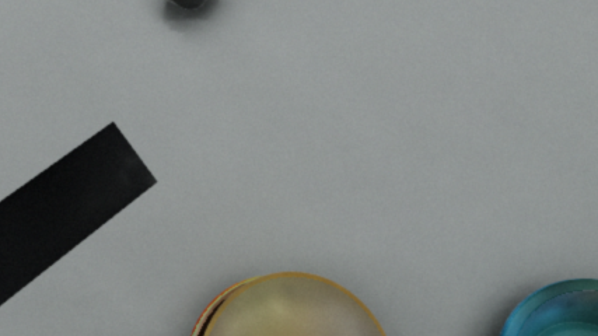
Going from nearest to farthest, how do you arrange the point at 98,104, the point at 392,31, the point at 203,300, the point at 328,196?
1. the point at 203,300
2. the point at 328,196
3. the point at 98,104
4. the point at 392,31

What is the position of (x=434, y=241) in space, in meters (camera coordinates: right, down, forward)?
(0.064, 0.035, 0.166)

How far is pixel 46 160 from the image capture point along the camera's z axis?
18.0cm

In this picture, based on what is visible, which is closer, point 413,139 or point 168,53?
point 413,139

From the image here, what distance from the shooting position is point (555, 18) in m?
0.228

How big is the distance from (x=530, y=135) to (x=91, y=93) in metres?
0.244

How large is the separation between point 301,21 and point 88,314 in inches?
7.80

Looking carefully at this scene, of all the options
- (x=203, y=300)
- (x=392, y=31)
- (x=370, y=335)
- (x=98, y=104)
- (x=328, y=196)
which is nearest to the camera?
(x=370, y=335)

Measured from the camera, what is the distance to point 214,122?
0.630ft

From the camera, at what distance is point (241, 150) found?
0.607ft

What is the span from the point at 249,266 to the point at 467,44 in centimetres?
18.3

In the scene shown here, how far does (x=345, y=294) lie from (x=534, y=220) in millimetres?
115

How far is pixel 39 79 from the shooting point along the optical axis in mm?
203

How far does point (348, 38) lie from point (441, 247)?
0.438 feet

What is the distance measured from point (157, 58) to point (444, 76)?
0.169 meters

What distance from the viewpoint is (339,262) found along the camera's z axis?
16.1 cm

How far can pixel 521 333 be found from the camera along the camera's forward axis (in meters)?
0.139

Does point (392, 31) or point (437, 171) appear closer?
point (437, 171)

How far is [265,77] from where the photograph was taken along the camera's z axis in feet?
0.674

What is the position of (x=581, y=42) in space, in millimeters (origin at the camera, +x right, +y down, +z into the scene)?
(169, -74, 220)

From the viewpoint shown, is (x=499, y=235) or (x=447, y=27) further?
(x=447, y=27)

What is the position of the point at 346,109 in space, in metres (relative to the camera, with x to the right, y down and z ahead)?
(0.026, -0.032, 0.197)

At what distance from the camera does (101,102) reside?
19.6 cm
